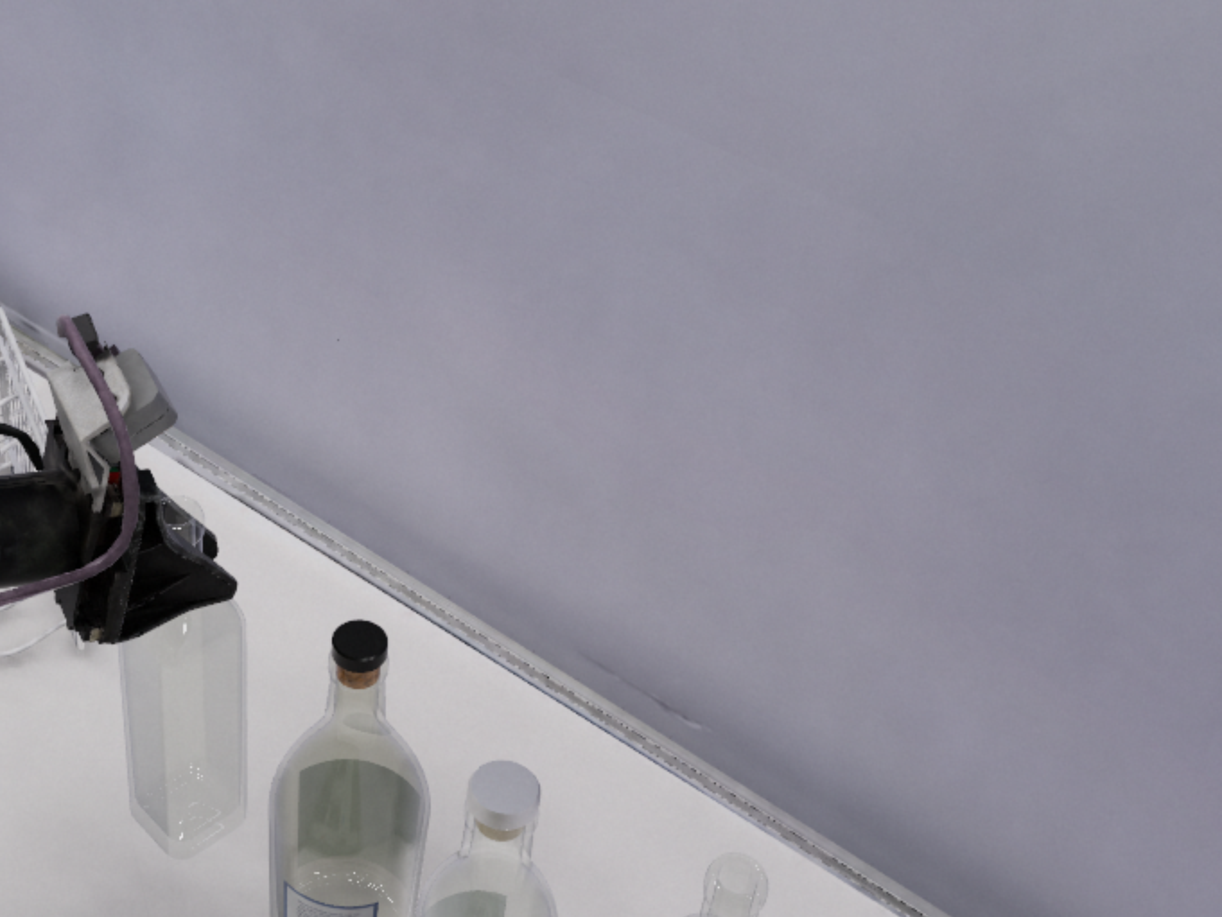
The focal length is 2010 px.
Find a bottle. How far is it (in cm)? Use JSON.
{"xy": [318, 871], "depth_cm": 108.7}
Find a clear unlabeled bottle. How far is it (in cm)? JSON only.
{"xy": [178, 731], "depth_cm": 111.9}
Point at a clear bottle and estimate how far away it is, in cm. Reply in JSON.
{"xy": [490, 887], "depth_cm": 100.1}
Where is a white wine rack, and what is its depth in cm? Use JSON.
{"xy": [26, 379], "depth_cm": 134.3}
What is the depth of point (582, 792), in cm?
128.4
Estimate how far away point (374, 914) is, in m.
1.110
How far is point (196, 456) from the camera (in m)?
1.556
